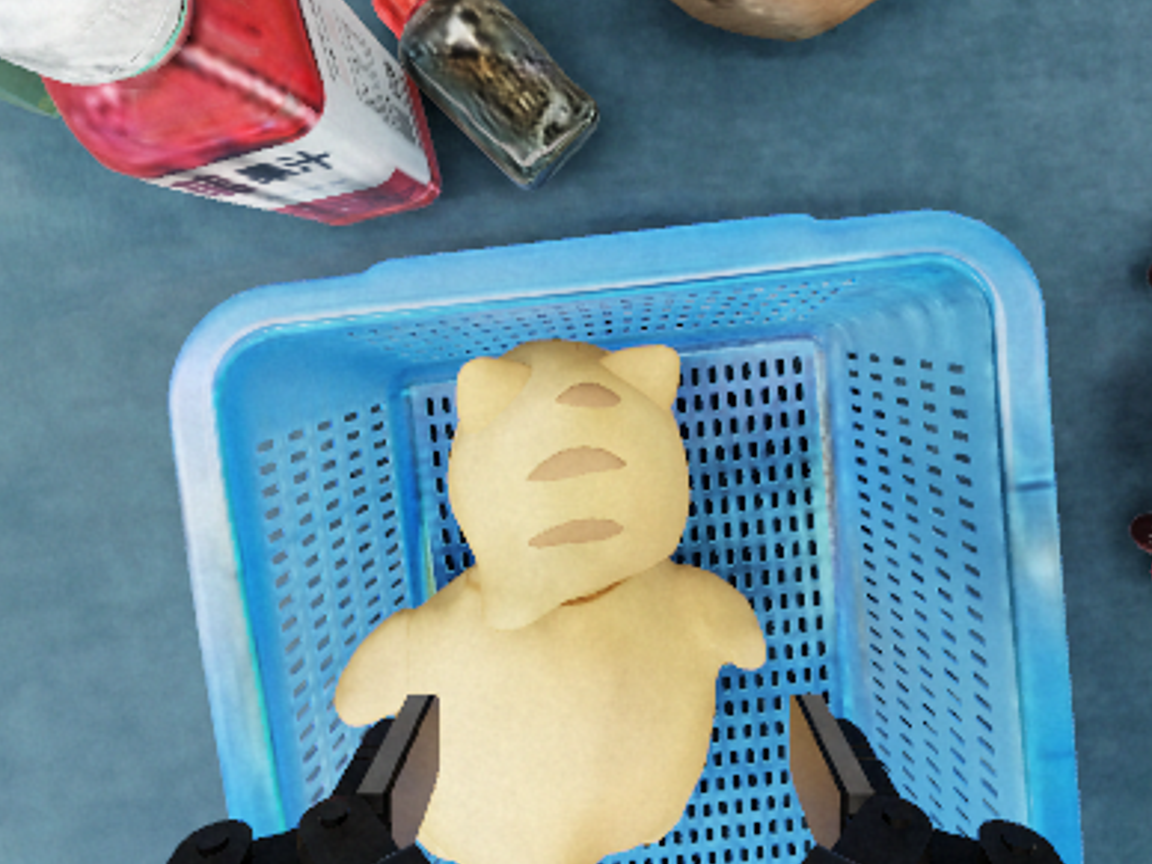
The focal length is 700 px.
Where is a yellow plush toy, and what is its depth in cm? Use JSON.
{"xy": [568, 740], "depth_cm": 22.4}
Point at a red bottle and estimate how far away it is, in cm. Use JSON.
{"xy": [256, 81], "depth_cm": 15.7}
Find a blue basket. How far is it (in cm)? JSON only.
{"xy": [268, 366], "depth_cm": 22.6}
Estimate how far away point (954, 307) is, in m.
0.22
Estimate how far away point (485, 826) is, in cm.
23.2
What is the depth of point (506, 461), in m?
0.22
